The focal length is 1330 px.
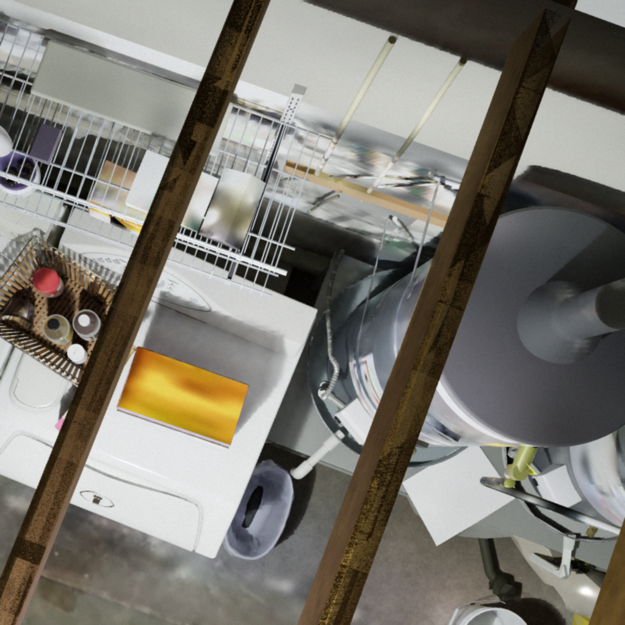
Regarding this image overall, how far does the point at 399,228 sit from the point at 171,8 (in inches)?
51.09

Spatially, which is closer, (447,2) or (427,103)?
(447,2)

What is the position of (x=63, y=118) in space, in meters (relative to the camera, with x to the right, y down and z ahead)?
(-0.660, -0.514, 3.526)

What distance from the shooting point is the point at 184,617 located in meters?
4.229

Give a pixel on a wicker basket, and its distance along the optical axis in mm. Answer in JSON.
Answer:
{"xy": [74, 376], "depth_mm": 3263}

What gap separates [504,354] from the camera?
98.37 inches

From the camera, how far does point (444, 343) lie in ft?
5.904

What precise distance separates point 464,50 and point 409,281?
34.12 inches

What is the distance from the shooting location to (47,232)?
333.4 cm

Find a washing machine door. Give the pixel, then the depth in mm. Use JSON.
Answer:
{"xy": [158, 517], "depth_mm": 3397}

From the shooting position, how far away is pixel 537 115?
2.312m

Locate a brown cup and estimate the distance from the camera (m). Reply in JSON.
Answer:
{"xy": [15, 312], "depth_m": 3.265}

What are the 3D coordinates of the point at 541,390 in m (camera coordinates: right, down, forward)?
(0.431, 0.146, 2.500)

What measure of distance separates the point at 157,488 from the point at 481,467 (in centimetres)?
105.7

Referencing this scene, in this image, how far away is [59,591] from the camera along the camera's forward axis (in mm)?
4190

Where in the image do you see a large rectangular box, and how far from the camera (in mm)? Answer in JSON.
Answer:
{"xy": [203, 403], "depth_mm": 3103}

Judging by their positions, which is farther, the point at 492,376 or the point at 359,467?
the point at 492,376

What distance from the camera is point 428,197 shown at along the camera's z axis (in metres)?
3.114

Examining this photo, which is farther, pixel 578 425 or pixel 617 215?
pixel 617 215

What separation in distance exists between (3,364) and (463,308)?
1.825m

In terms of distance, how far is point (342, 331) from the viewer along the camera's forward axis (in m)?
3.787
